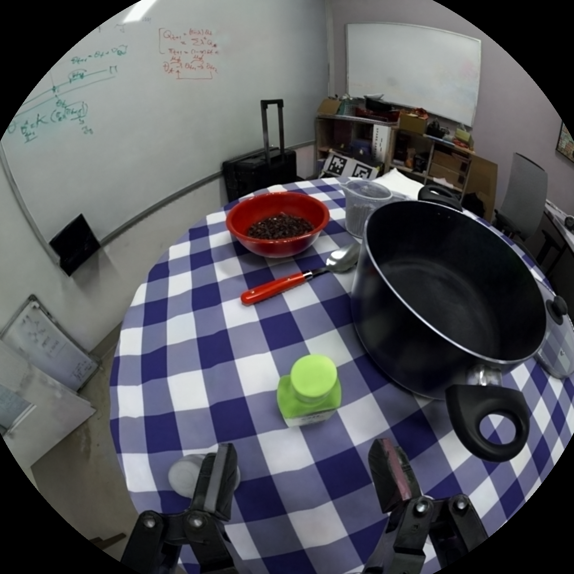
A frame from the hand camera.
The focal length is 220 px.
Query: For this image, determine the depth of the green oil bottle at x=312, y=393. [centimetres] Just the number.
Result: 9.6
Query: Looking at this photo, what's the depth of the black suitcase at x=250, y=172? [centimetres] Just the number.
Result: 107.6
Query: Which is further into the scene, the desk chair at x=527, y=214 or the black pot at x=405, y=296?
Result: desk chair
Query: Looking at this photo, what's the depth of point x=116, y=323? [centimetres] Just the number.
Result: 102.3
